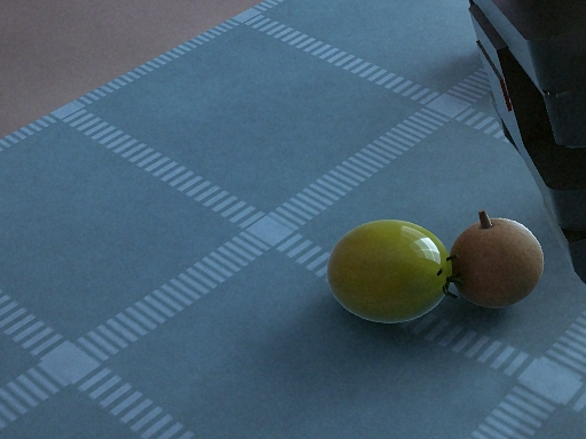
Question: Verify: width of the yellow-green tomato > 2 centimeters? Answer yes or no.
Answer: Yes.

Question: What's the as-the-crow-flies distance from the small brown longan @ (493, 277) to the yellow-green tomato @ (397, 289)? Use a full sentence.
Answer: The 3D distance between the small brown longan @ (493, 277) and the yellow-green tomato @ (397, 289) comes to 2.8 centimeters.

